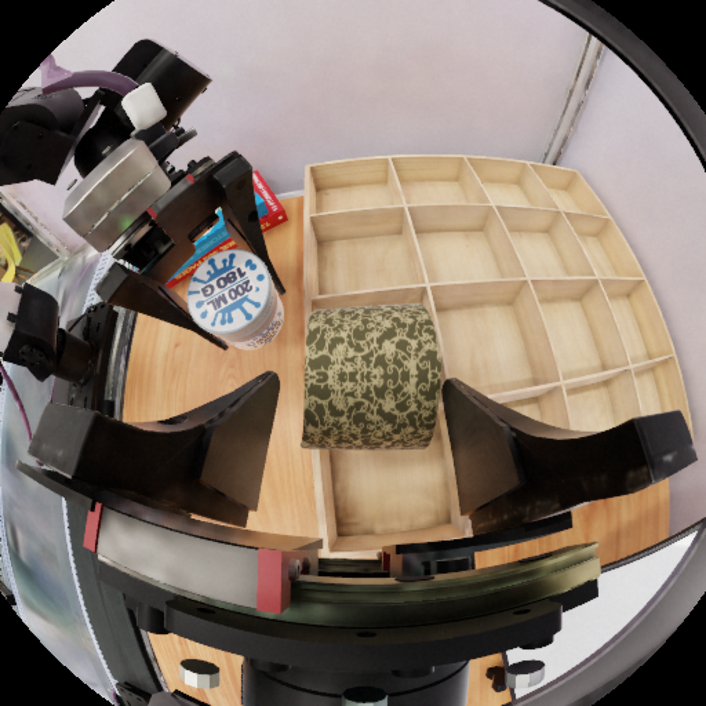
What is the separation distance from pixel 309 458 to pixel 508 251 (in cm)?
30.1

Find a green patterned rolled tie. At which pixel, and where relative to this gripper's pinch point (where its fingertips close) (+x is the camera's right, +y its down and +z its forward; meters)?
[348,378], offset (-0.005, 0.003, -0.001)

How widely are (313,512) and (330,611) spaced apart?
0.249 m

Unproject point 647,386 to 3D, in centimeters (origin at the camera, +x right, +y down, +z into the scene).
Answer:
(38.3, 4.4, 24.2)

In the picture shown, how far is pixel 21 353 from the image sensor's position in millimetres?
167

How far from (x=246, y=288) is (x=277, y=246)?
0.201 metres

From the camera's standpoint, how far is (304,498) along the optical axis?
0.817 feet

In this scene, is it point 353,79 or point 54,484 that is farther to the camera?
point 353,79

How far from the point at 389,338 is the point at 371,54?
39.0cm

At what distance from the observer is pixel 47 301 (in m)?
0.201

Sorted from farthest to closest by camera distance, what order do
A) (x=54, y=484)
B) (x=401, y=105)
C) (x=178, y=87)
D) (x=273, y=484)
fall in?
(x=401, y=105) → (x=273, y=484) → (x=178, y=87) → (x=54, y=484)

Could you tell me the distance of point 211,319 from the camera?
173 mm

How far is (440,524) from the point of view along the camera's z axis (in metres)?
0.227

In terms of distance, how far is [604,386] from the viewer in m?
0.252

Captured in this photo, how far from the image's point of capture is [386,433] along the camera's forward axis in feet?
0.499

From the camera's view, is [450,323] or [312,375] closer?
[312,375]

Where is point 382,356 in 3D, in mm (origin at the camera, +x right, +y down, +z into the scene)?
(15, 2, 144)

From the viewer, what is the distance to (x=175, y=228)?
0.484 feet
